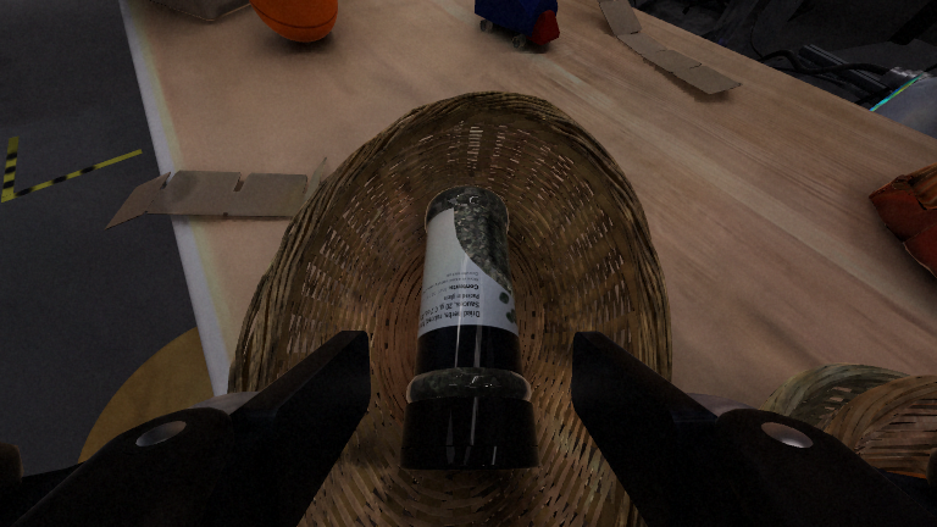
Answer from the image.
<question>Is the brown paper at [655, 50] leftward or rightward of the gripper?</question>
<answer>right</answer>
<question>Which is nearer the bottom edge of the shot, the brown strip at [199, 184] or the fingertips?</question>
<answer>the fingertips</answer>
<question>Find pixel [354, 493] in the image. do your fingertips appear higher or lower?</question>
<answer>higher</answer>
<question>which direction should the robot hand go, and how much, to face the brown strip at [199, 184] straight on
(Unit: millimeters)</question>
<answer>left: 198 millimetres, up: 73 millimetres</answer>
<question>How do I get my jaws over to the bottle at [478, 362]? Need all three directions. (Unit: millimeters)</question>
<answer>right: 3 millimetres, down: 9 millimetres, forward: 17 millimetres</answer>
